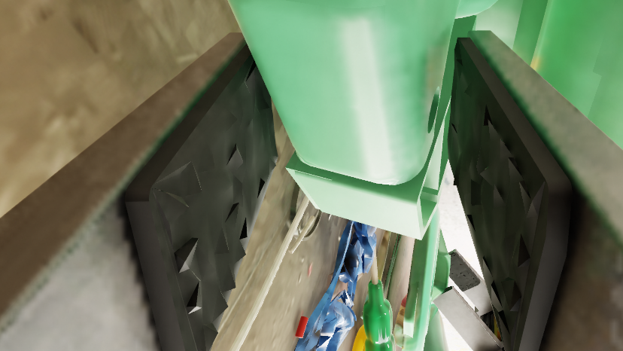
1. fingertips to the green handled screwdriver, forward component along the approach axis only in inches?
5.7 in
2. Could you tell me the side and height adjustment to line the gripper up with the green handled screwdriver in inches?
0.2 in to the right, 8.6 in down
